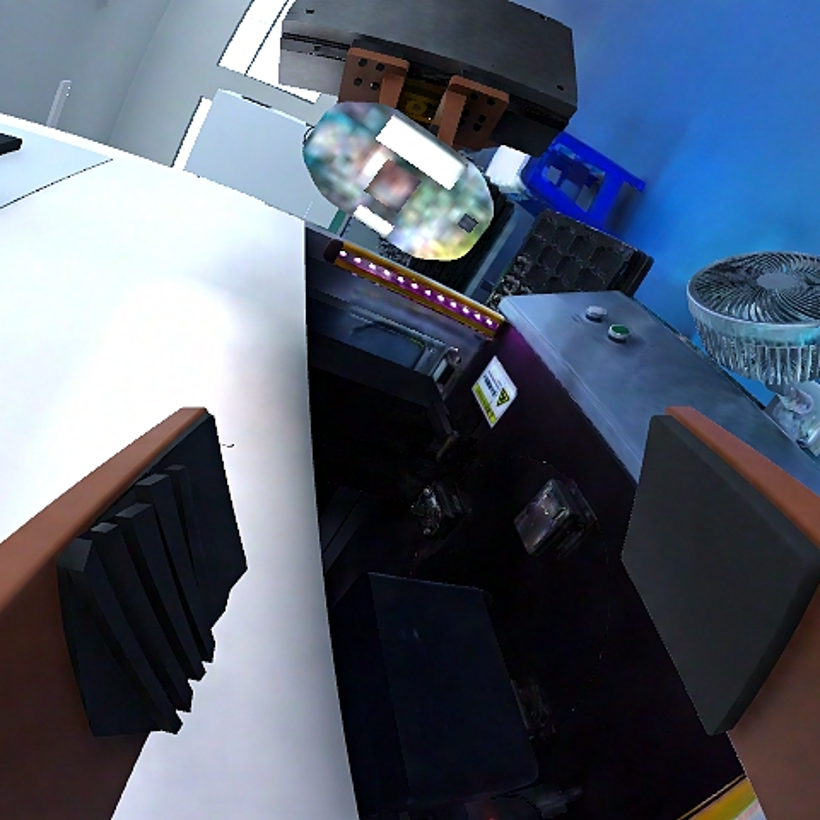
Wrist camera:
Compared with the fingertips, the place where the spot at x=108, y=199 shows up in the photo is higher.
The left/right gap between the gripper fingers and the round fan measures 0.319 m right.
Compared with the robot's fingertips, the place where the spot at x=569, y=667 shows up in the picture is lower.
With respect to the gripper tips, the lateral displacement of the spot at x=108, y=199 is 0.268 m left.
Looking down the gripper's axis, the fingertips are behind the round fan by 0.254 m.
